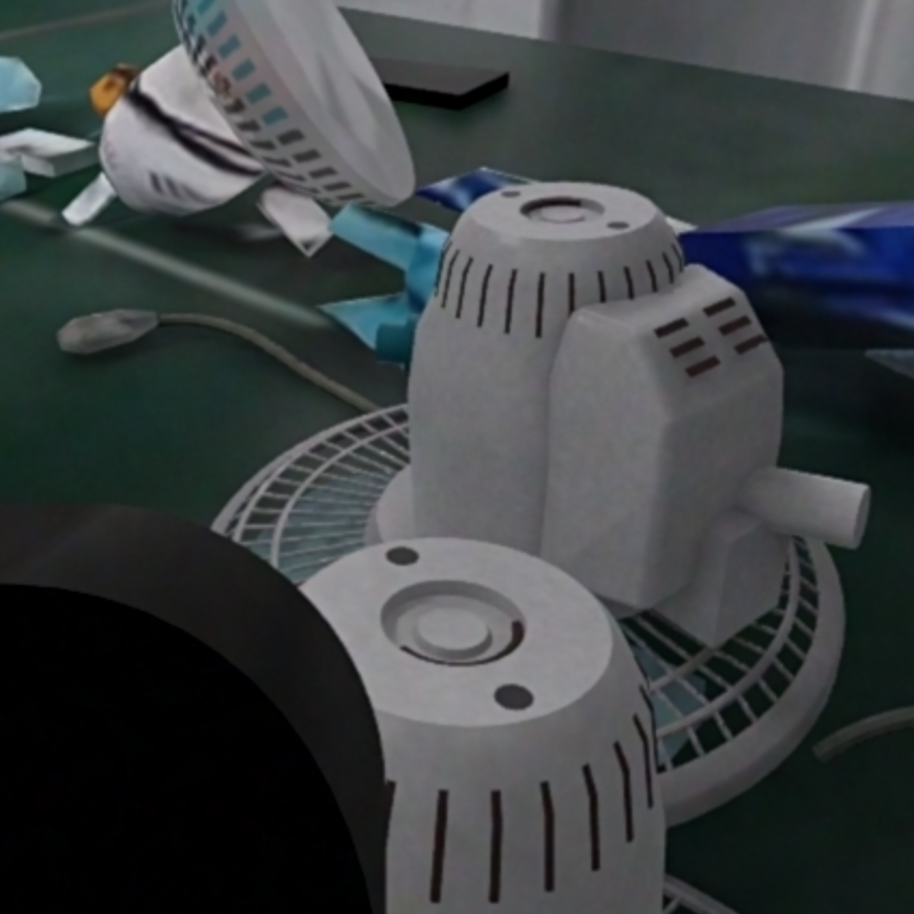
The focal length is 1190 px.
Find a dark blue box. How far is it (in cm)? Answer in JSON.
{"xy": [798, 274], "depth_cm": 59.5}
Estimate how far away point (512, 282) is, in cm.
32.6
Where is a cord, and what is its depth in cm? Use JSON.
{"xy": [826, 749], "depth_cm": 34.2}
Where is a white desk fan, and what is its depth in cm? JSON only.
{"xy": [588, 325], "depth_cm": 31.7}
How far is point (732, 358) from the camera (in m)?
0.325
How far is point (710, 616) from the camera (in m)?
0.345
